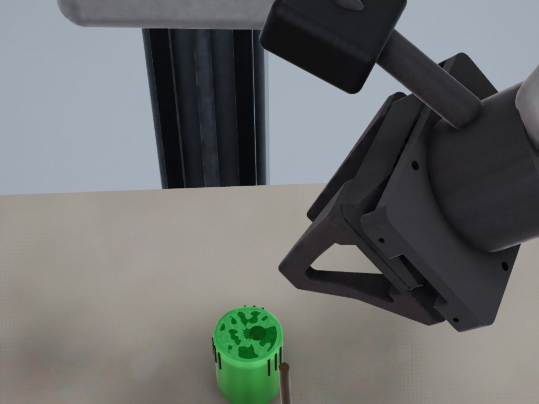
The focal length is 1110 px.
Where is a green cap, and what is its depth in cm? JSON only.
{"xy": [235, 356], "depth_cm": 56.9}
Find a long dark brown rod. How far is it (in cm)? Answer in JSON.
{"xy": [285, 394], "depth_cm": 37.6}
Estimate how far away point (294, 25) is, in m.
0.389
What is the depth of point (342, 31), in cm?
38.9
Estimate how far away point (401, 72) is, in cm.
40.3
